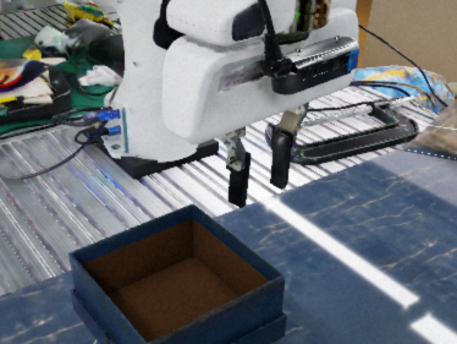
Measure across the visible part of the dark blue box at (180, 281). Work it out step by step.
True size: about 15.6 cm
Endpoints: (100, 325), (247, 246)
Size in the image = sqrt((247 - 100)^2 + (325 - 246)^2) = 167 px
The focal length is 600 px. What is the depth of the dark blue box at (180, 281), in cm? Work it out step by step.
Depth = focal length * true size / size in the image = 600 * 15.6 / 167 = 56.0 cm
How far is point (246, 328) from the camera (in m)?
0.536
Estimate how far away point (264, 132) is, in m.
1.132
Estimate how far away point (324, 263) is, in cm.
79.9
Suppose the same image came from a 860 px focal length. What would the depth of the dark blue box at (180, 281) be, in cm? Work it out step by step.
Depth = focal length * true size / size in the image = 860 * 15.6 / 167 = 80.3 cm
